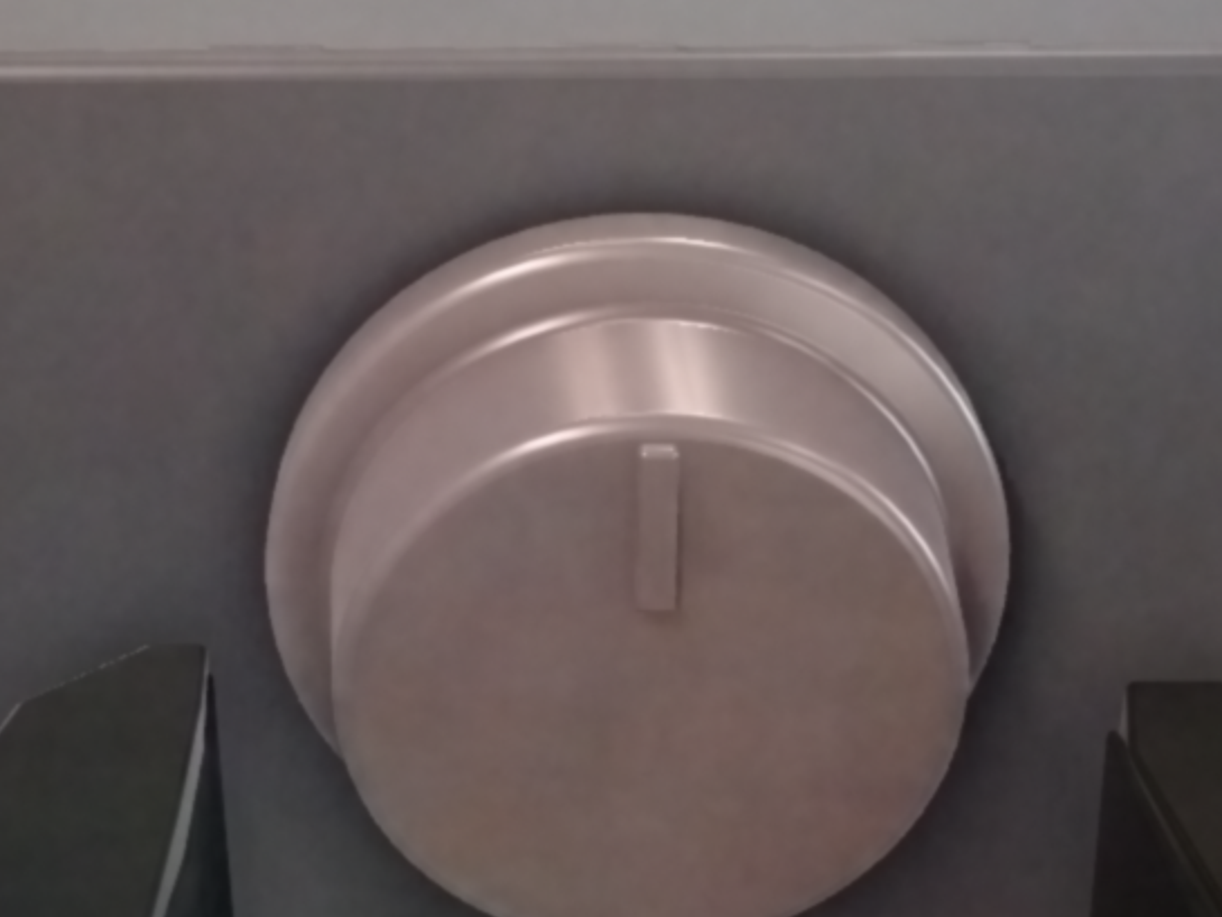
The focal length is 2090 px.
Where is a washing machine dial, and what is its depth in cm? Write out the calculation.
Position in the image: (738, 460)
Edge pixels: (452, 260), (846, 885)
Span in the image = √((846 − 452)² + (885 − 260)²) = 739 px
Physical span ≈ 4.6 cm
Depth = focal length × physical span ÷ span in the image = 2090 × 4.6 ÷ 739 = 13.0 cm
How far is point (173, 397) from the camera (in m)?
0.14
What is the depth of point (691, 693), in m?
0.12
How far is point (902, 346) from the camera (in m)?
0.13
